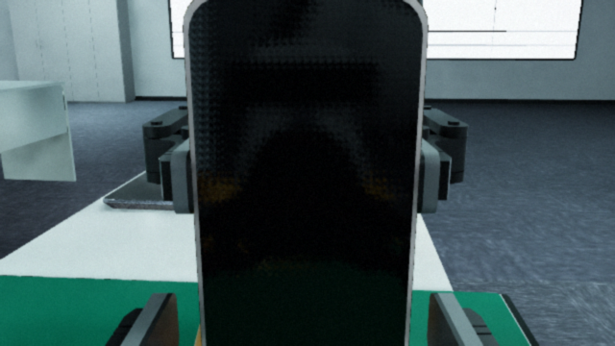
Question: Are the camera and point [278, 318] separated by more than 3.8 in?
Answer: yes

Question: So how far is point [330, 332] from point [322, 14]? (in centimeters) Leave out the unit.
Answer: 10.7

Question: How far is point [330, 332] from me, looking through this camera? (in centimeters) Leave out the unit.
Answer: 17.7

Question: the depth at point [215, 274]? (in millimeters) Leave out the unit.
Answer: 171

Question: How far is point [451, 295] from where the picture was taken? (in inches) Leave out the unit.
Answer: 6.4

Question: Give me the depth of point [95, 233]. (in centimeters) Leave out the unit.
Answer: 77.6

